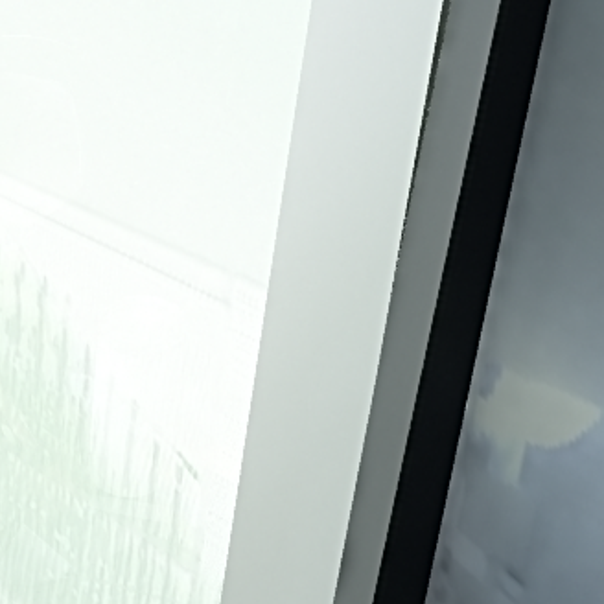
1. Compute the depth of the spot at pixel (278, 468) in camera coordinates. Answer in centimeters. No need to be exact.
Around 243 centimetres.
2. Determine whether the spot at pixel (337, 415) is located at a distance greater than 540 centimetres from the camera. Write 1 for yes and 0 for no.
0
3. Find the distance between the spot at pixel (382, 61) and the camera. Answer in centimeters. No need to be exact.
Around 226 centimetres.
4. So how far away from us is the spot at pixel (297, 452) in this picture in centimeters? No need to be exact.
Around 244 centimetres.
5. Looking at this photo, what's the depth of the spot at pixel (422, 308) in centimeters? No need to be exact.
Around 239 centimetres.
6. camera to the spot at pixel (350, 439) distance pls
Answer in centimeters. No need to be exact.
Around 247 centimetres.
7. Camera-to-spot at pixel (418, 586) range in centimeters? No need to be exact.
Around 256 centimetres.
